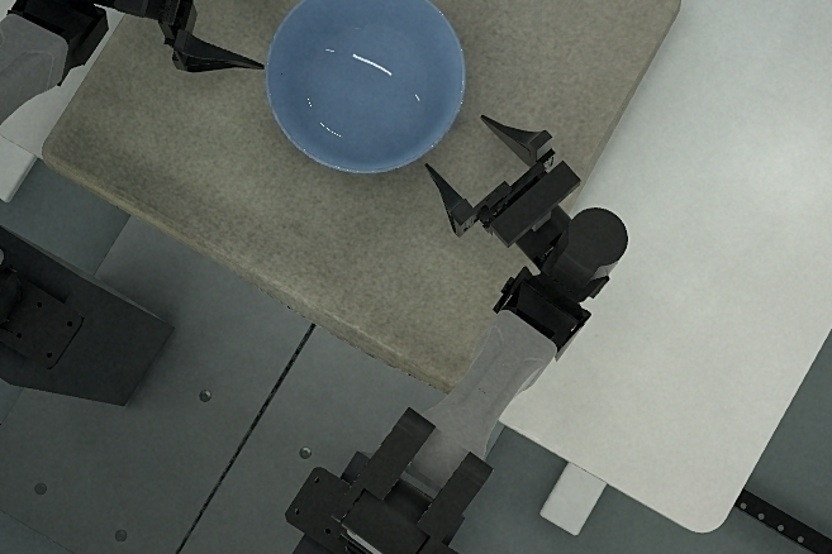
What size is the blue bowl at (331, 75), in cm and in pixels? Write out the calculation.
True size: about 20.0 cm
Edge pixels: (295, 145), (435, 5)
Size in pixels = sqrt((435 - 295)^2 + (145 - 5)^2) = 198 px
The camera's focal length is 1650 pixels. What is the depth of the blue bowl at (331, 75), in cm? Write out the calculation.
Depth = focal length * true size / size in pixels = 1650 * 20.0 / 198 = 166.7 cm
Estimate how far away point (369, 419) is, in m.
2.49
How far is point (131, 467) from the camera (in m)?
2.47
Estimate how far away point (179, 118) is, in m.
1.73
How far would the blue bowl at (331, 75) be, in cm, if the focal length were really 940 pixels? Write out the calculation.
Depth = focal length * true size / size in pixels = 940 * 20.0 / 198 = 94.9 cm
